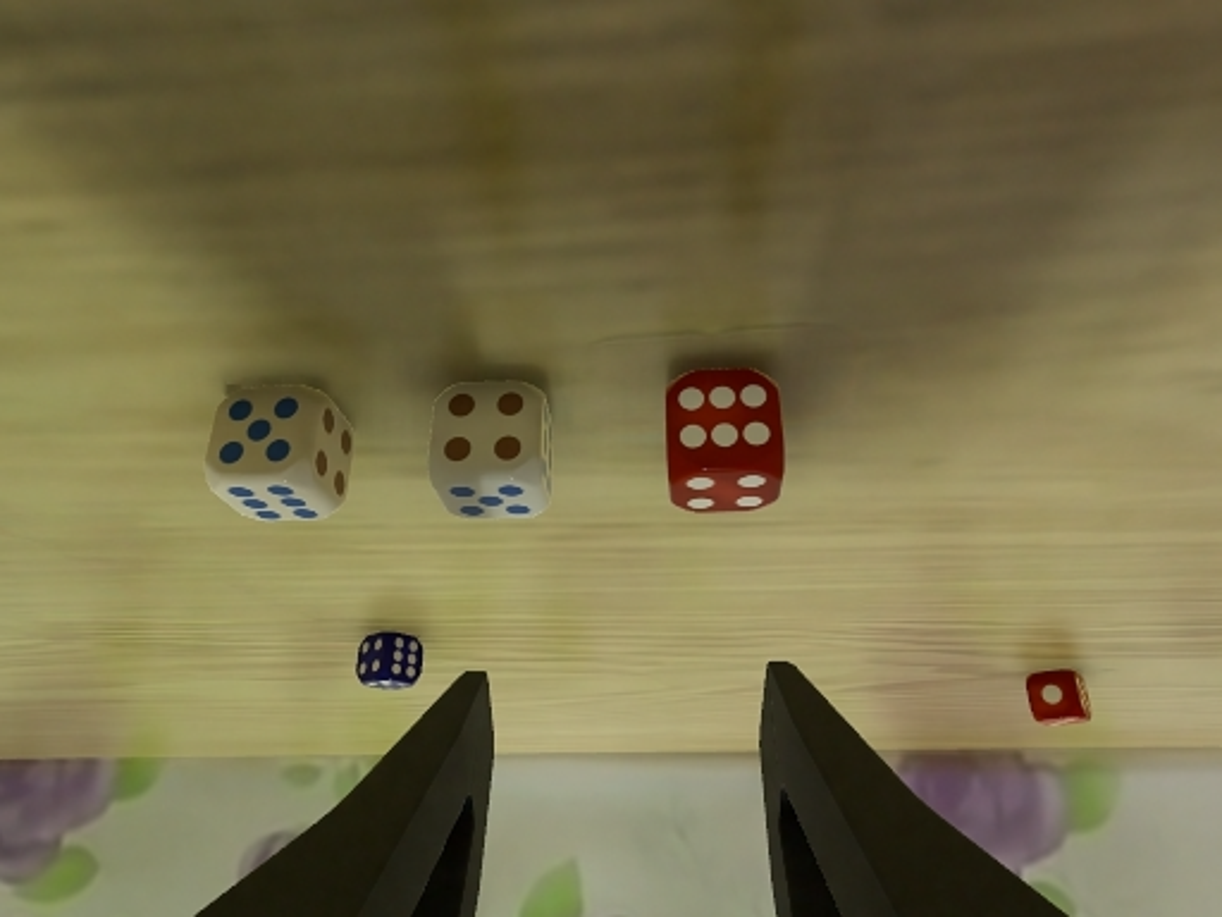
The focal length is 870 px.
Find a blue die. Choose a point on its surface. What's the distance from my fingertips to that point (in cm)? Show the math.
Where the fingertips would meet: pixel (625, 703), depth ≈ 11.2 cm
Blue die: pixel (380, 655), depth ≈ 21.6 cm
Ahead = object depth - fingertip depth = 21.6 - 11.2 = 10.4 cm
Right of the fingertips ≈ -5.9 cm
Down from the fingertips ≈ 1.7 cm
Distance = √(ahead² + right² + down²) = √(10.4² + (-5.9)² + 1.7²) = 12.1 cm
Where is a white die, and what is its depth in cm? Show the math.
Location: (309, 471)
Edges: (205, 452), (352, 452)
Size in the image = 352 - 205 = 147 px
True size ≈ 1.8 cm
Depth = focal length × true size / size in the image = 870 × 1.8 / 147 = 10.7 cm
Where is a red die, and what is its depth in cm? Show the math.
Location: (743, 464)
Edges: (725, 367), (725, 510)
Size in the image = 510 - 367 = 143 px
True size ≈ 1.8 cm
Depth = focal length × true size / size in the image = 870 × 1.8 / 143 = 11.0 cm
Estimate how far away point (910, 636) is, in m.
0.22
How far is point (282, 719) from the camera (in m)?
0.34
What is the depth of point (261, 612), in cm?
20.5
